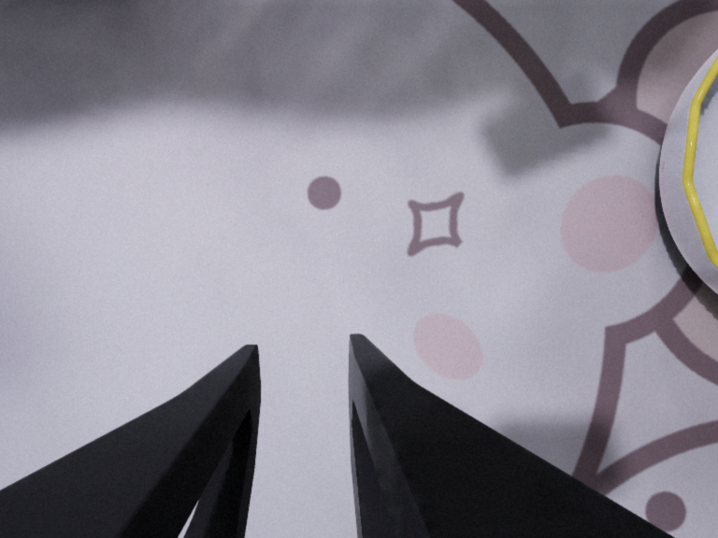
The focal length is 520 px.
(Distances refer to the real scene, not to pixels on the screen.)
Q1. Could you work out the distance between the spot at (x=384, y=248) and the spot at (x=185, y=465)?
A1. 19.3 centimetres

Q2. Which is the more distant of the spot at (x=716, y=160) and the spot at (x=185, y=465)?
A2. The spot at (x=716, y=160)

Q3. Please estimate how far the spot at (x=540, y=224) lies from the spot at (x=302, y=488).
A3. 16.8 centimetres

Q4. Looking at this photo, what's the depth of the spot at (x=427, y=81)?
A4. 25.0 centimetres

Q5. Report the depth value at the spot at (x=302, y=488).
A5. 24.2 centimetres

